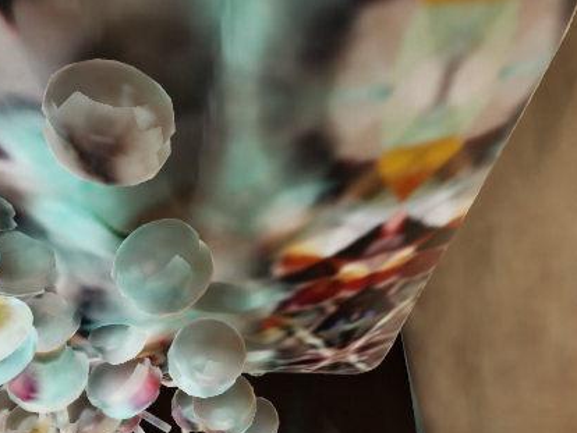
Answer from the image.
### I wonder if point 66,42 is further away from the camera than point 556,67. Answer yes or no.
No.

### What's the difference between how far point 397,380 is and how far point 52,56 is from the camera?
Approx. 23.7 cm.

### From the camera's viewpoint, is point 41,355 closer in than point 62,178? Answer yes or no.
No.

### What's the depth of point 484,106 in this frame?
Approx. 13.6 cm.

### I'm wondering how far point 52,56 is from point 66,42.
Approx. 0.4 cm.

